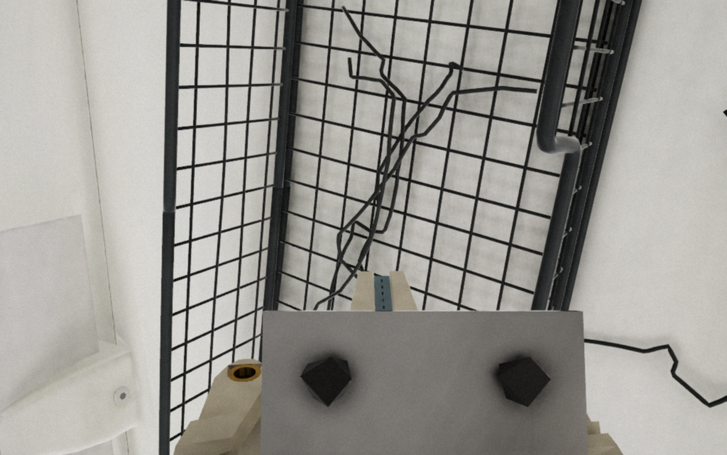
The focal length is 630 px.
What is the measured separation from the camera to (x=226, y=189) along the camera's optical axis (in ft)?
0.88

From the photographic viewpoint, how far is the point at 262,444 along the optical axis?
5.2cm

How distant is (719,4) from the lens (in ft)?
0.52

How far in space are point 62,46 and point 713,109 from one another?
28.4cm

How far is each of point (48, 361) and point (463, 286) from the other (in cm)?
20.9

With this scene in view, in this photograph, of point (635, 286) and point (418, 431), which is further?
point (635, 286)

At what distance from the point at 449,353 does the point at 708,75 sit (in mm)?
147

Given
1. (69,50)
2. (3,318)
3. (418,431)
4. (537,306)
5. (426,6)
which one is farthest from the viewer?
(69,50)

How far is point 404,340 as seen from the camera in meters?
0.05

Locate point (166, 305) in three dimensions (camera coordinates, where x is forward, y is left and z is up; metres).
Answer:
(0.207, 0.065, -0.025)

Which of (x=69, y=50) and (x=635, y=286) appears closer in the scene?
(x=635, y=286)

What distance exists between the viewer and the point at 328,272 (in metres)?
0.25

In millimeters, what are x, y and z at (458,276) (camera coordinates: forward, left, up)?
(215, -32, -17)

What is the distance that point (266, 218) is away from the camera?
241mm

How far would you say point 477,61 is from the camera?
19.7 centimetres

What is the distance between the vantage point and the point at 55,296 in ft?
0.99

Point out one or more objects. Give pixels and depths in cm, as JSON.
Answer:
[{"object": "slightly bent dark rod", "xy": [493, 89], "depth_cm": 18.6}, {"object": "long dark kinked rod", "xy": [451, 72], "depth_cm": 19.4}, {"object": "thin black bent rod", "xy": [616, 345], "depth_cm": 18.8}, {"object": "thin bent dark rod", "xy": [380, 80], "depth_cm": 20.2}, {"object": "black wire rack", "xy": [576, 241], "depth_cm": 18.7}]

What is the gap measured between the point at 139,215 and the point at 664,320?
9.07 inches
